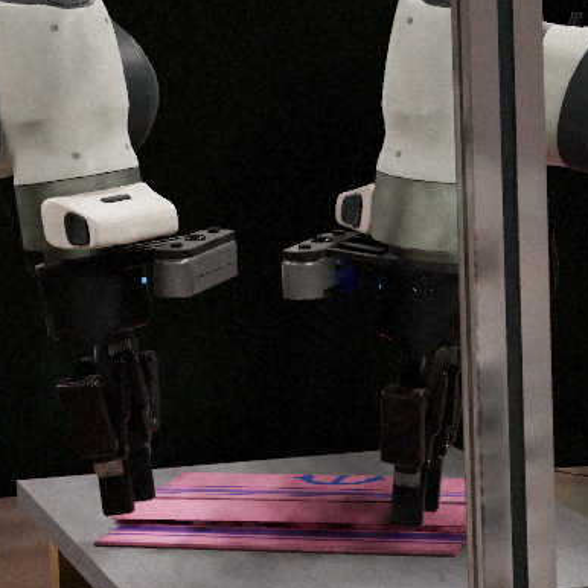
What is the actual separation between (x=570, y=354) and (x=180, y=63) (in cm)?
45.2

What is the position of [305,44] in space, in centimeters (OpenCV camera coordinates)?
(1.0, -22.8, 276.1)

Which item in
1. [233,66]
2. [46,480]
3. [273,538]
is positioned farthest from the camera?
[233,66]

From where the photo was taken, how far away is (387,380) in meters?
2.802

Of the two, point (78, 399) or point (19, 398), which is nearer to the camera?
point (78, 399)

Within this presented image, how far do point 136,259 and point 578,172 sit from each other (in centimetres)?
82.7

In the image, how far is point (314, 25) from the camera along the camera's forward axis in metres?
2.760

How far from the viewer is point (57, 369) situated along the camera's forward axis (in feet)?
9.036

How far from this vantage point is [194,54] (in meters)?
2.754

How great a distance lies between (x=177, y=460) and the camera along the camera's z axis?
2764mm

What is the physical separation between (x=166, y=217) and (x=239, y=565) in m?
0.242

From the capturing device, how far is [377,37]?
277.1 centimetres

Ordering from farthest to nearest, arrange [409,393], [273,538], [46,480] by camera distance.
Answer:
[46,480]
[273,538]
[409,393]

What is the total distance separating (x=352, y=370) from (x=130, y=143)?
0.752 m

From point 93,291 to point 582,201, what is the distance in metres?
0.844

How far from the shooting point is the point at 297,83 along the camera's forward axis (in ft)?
9.067

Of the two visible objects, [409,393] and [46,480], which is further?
[46,480]

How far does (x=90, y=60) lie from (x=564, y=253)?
849 mm

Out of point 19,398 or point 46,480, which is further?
point 19,398

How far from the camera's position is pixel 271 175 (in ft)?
9.077

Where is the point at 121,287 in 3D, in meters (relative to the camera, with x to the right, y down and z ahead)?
(-0.119, -0.005, 2.065)

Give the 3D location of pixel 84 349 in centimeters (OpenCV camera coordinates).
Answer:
(-14.4, 3.8, 206.4)

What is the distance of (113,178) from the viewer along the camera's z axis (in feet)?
6.749
